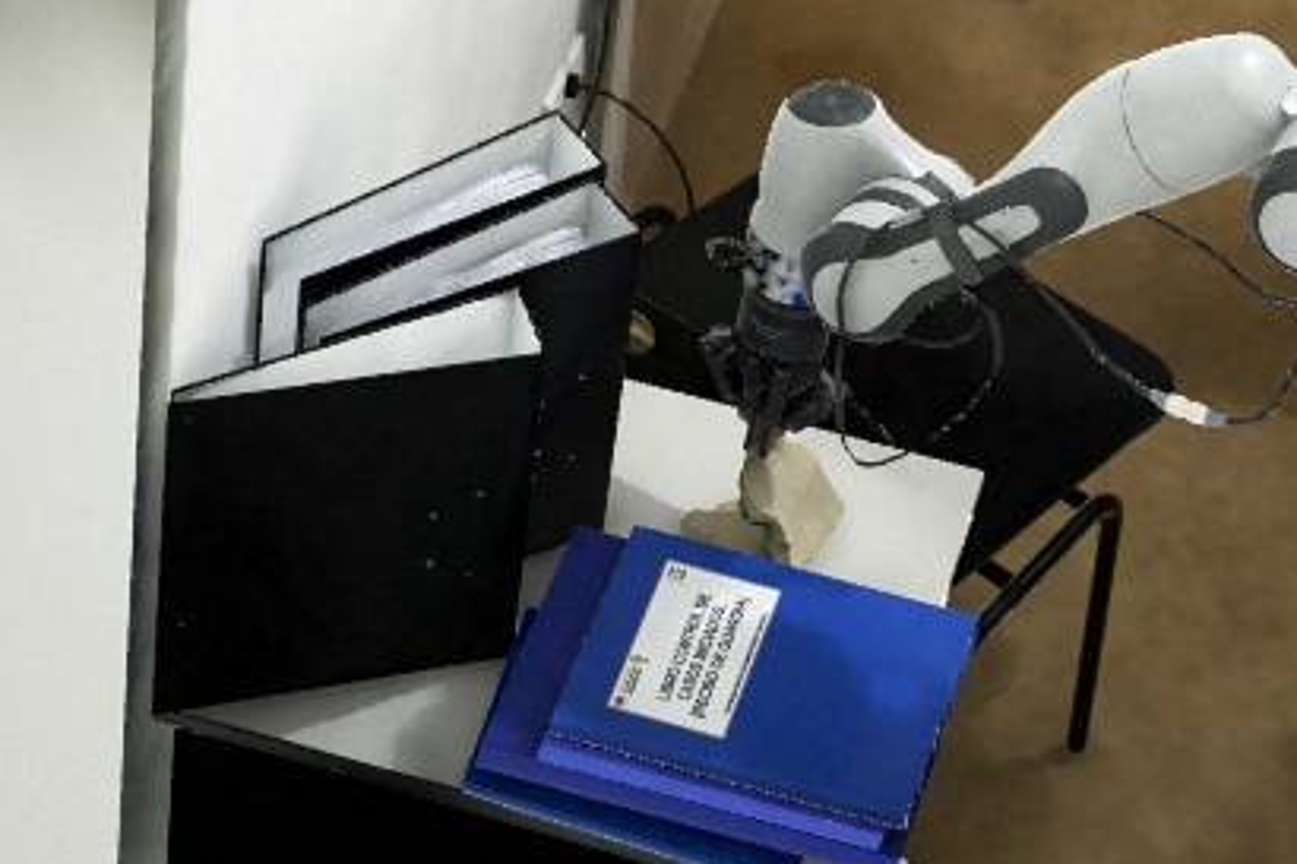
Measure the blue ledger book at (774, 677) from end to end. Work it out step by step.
Actual size ≈ 28.6 cm
Opposite edges: (592, 628), (942, 723)
Size in pixels = √((942 − 592)² + (723 − 628)²) = 363 px
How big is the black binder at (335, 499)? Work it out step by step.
Actual size ≈ 29.5 cm
Opposite edges: (161, 529), (533, 467)
Size in pixels = √((533 − 161)² + (529 − 467)²) = 377 px
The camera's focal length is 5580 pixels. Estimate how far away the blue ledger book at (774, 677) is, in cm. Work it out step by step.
Depth = focal length × actual size / size in pixels = 5580 × 28.6 / 363 = 439.6 cm
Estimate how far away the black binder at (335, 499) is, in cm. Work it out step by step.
Depth = focal length × actual size / size in pixels = 5580 × 29.5 / 377 = 436.6 cm
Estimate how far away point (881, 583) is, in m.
4.62
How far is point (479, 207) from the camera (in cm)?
443.2
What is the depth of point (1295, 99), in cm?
416.7
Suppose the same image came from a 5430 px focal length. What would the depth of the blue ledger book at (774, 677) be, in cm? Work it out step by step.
Depth = focal length × actual size / size in pixels = 5430 × 28.6 / 363 = 427.8 cm
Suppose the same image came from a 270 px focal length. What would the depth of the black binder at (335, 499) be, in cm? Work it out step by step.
Depth = focal length × actual size / size in pixels = 270 × 29.5 / 377 = 21.1 cm
